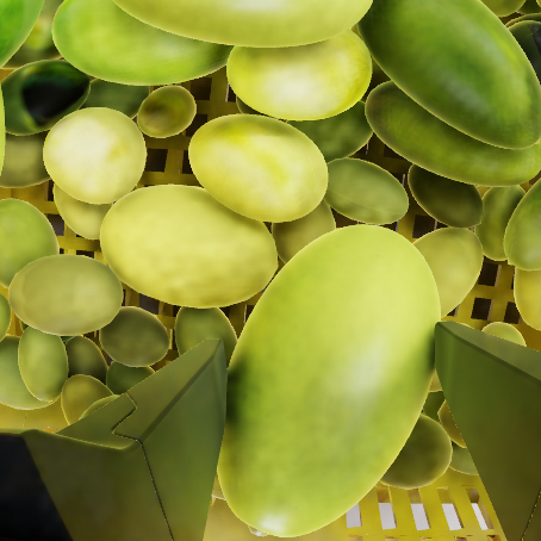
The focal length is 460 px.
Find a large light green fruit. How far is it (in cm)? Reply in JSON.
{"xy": [315, 410], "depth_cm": 9.1}
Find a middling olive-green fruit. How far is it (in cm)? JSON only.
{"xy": [60, 300], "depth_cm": 17.6}
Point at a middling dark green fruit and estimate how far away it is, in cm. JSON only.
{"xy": [464, 49], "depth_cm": 10.9}
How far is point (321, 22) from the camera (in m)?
0.098
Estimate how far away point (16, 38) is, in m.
0.127
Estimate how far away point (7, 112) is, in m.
0.166
